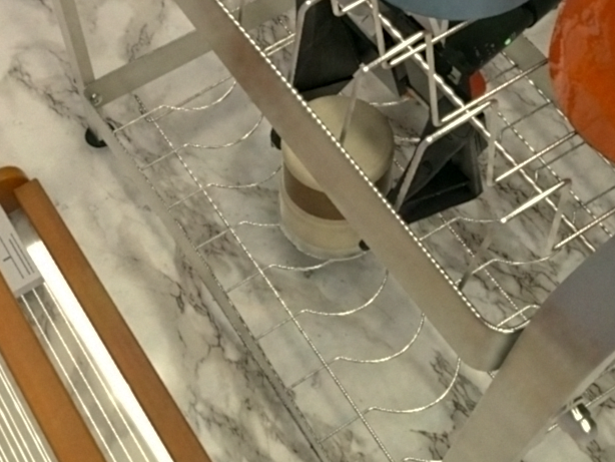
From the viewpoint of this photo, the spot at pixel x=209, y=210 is 69.9 cm away.
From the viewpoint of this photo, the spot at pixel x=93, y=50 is 77.0 cm away.
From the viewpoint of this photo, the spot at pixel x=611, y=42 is 28.6 cm away.
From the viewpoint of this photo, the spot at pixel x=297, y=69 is 59.2 cm away.
